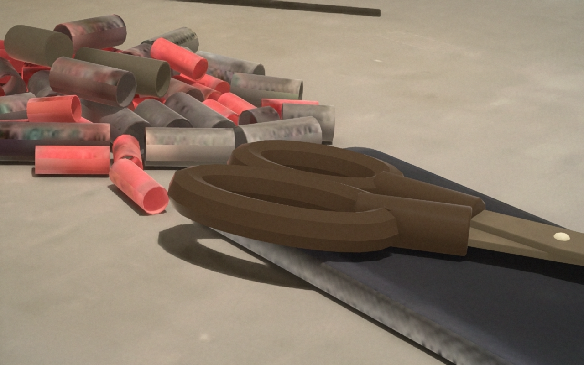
The camera sees the mottled grey tube segment seen at (78, 81) at a depth of 42 centimeters.
The estimated depth of the red tube segment seen at (128, 171) from the camera is 38 centimeters.
The actual distance between the mottled grey tube segment seen at (78, 81) and the red tube segment seen at (128, 171) is close to 5 centimeters.
Seen from the camera, the spot at (244, 67) lies further off than the spot at (90, 136) by about 7 centimeters.
In camera coordinates, the spot at (435, 228) has a depth of 33 centimeters.
Measured from the camera, the spot at (331, 130) is 43 centimeters away.
